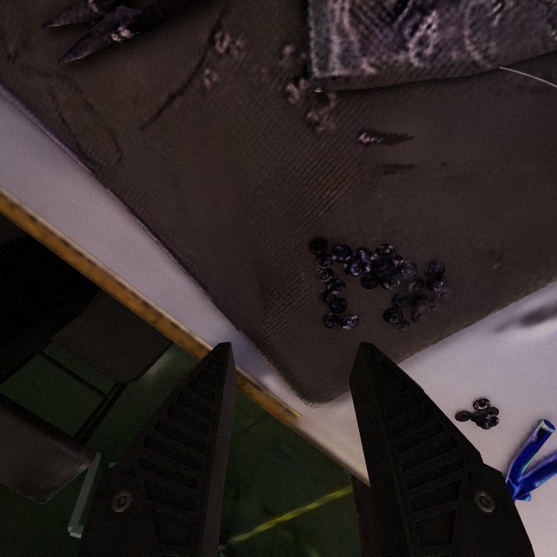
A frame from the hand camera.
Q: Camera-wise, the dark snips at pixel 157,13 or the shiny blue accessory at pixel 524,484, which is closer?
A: dark snips
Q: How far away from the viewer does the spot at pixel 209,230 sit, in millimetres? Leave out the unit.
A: 163
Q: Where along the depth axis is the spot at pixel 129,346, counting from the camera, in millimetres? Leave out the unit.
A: 773
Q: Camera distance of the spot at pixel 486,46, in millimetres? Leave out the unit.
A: 117
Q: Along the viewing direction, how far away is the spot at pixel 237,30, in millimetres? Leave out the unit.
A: 125
